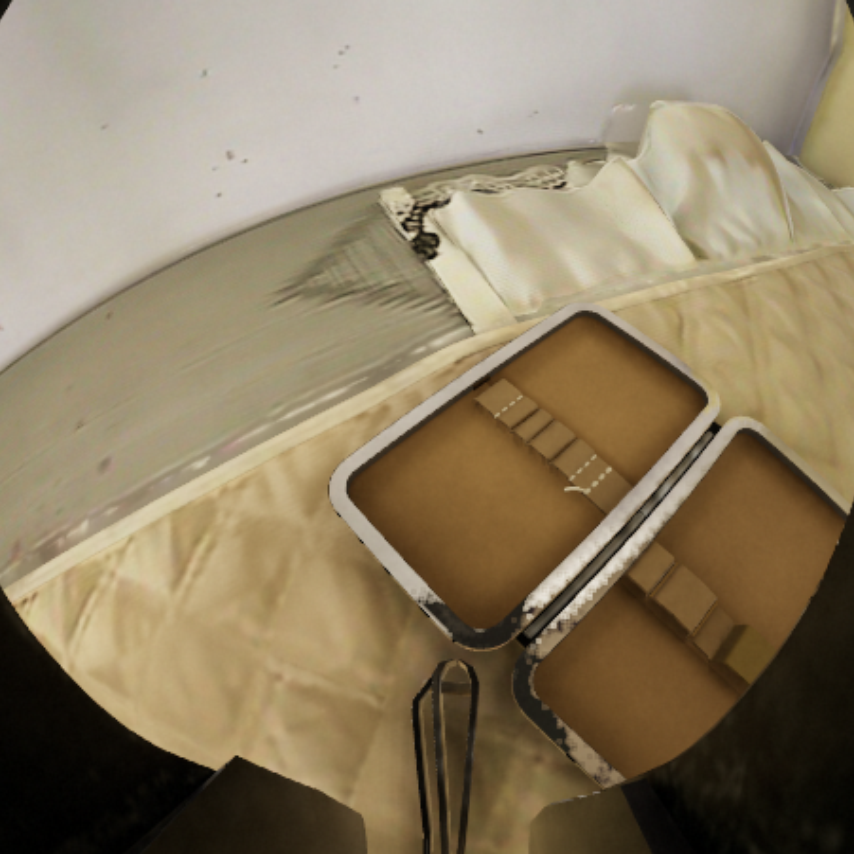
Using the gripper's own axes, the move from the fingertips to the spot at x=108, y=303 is 7.6 inches left, 6.3 inches up and 4.6 inches forward.
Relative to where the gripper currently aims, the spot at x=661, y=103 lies 4.9 inches right and 11.7 inches up.
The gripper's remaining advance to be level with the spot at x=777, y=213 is 5.0 inches.
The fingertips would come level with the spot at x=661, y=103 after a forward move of 4.9 inches.
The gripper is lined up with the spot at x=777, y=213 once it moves 7.4 inches right and 8.8 inches up.
